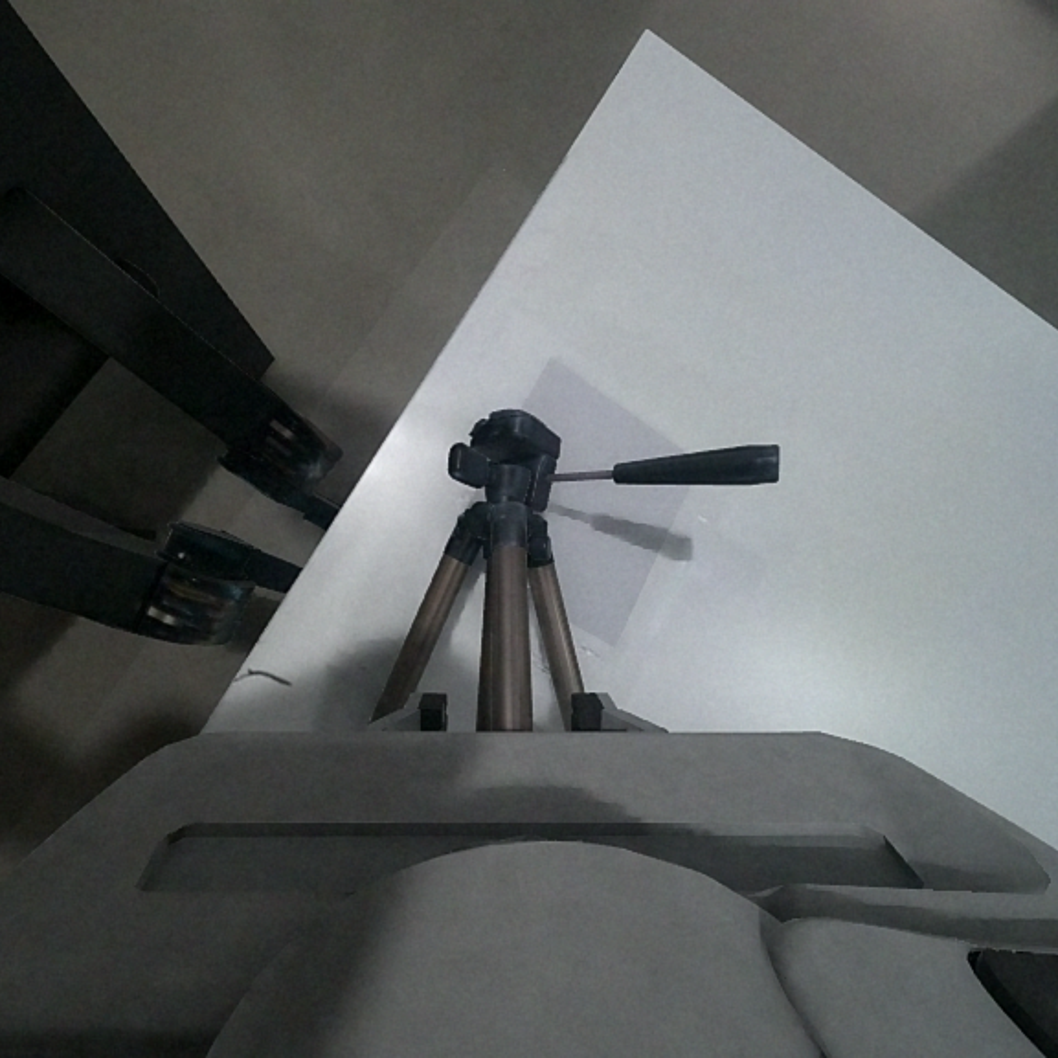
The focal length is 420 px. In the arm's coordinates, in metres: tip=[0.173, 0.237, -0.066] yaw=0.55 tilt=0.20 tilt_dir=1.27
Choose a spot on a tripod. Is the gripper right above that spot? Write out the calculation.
Tripod: pixel (496, 436)
Going straight down, the gripper lands at: (503, 699)
Offset right in the image ~ 0.009 m
Offset up in the image ~ 0.140 m
Image right, in the arm's axes = (cos(yaw), sin(yaw)) = (cos(0.55), sin(0.55)) = (0.853, 0.523)
Image up, in the arm's axes = (-sin(yaw), cos(yaw)) = (-0.523, 0.853)
Move = offset right * image right + offset up * image up = 0.009 * (0.853, 0.523) + 0.140 * (-0.523, 0.853) = (-0.066, 0.124) m
New position = tip + move = (0.173, 0.237) + (-0.066, 0.124) = (0.107, 0.361) m
Distance to move = sqrt((-0.066)**2 + 0.124**2) = 0.140 m
Lined up (within 0.02 m)? 0.140 >= 0.02, so no
